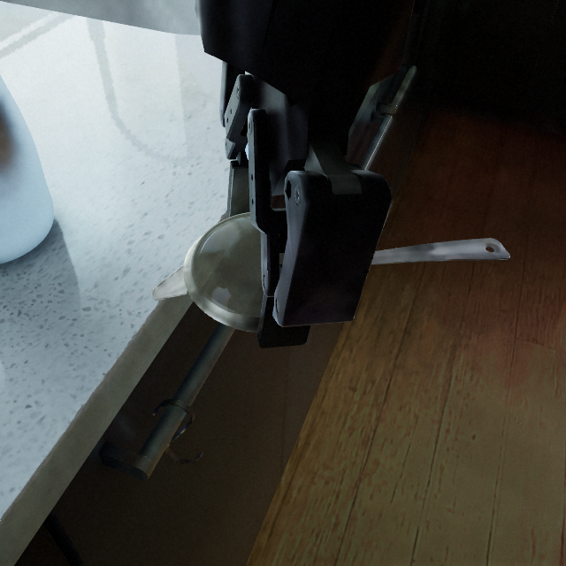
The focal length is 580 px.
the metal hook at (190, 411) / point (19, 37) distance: 46.5 cm
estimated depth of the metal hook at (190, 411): 38.7 cm
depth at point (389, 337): 152.2 cm
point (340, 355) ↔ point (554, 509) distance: 57.4 cm
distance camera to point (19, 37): 61.4 cm
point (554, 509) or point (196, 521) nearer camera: point (196, 521)
